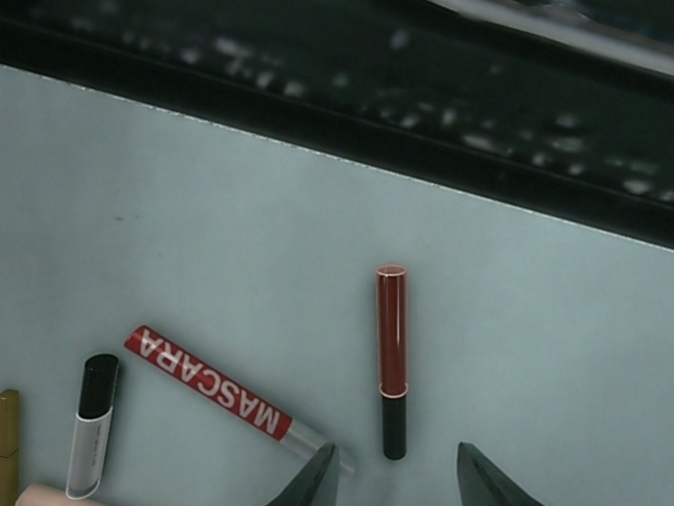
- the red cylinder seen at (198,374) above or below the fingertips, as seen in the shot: above
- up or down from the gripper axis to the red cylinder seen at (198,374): down
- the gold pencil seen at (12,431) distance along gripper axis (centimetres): 5
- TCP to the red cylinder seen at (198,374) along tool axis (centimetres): 5
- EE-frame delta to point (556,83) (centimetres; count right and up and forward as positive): +7, +10, +10
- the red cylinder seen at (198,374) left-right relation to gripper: left
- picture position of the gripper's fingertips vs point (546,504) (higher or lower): higher
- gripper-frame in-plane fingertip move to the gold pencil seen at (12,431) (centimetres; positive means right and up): -21, -8
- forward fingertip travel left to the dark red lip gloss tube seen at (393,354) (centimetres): 5
